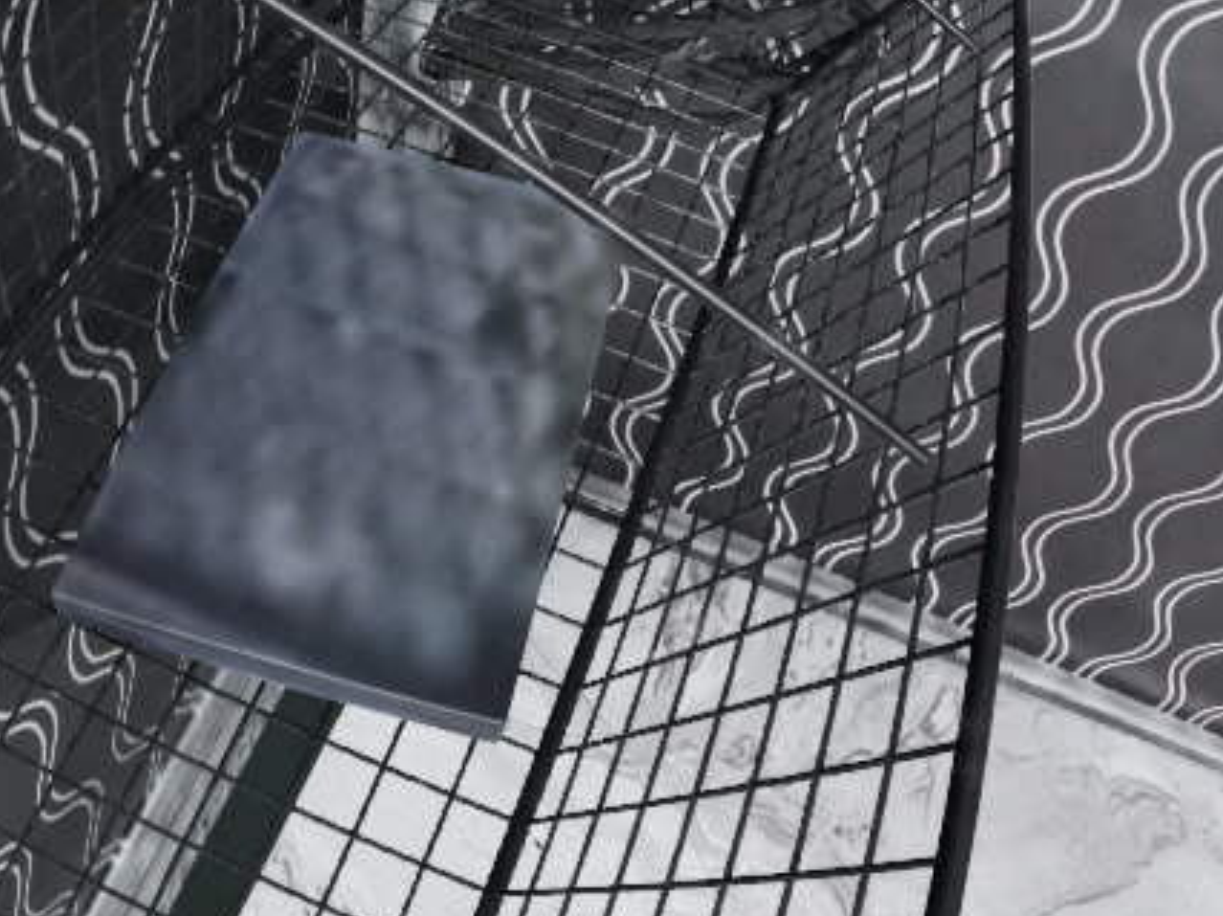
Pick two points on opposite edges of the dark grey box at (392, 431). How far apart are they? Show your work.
True span ≈ 7.3 cm
Opposite edges: (163, 369), (568, 479)
Apparent span = √((568 - 163)² + (479 - 369)²) = 420 px
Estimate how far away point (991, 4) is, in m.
0.311
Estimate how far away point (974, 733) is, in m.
0.094
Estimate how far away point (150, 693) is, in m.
0.420
